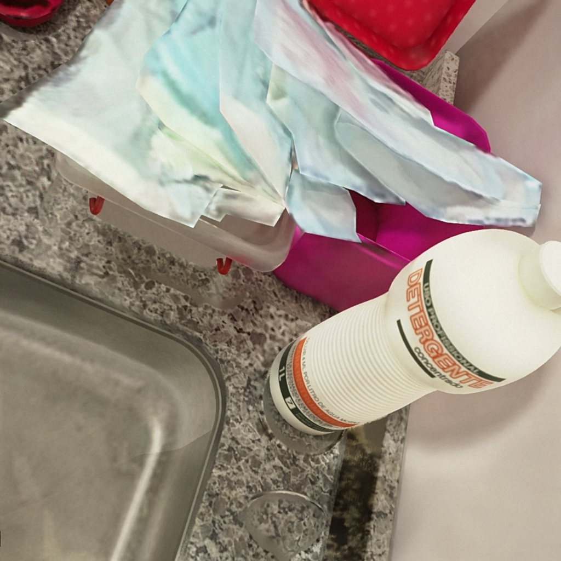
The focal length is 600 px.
How much farther away does point [196, 421] sit than the pale crumpled packaging at [265, 209]? In millimeters, please. Number only.
148
How much farther than point [445, 314] is the tall white detergent bottle at [359, 353] from the camera? In millimeters, please. Number only.
77
Where along the depth axis is point [207, 537], counting from the camera? In millimeters, please. Number only.
425
Point [277, 69] — depth? In millimeters, please. Number only.
379
